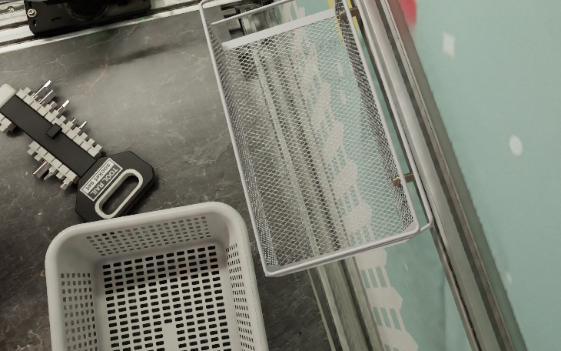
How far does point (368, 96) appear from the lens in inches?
18.03

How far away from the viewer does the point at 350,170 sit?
0.731m

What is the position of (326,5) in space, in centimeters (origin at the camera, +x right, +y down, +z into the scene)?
(5.7, -20.9, 63.6)

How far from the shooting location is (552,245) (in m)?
0.326

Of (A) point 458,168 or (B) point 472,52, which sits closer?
(B) point 472,52

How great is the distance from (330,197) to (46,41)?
54.3cm

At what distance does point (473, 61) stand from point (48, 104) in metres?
0.682

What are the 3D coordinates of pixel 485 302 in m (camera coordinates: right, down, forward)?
(0.158, 0.098, 0.399)

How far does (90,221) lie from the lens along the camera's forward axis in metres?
0.780

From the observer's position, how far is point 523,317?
1.246 ft

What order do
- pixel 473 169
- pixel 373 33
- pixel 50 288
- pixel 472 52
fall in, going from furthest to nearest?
pixel 50 288
pixel 373 33
pixel 473 169
pixel 472 52

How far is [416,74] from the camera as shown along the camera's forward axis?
1.407 ft

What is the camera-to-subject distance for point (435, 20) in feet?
1.295

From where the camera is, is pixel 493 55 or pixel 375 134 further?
pixel 375 134

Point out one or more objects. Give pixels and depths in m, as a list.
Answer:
- white plastic basket (220, 224): 0.741 m
- wire basket (232, 113): 0.467 m

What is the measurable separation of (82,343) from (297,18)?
22.16 inches

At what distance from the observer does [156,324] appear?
30.33 inches

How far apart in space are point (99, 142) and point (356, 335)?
0.514 meters
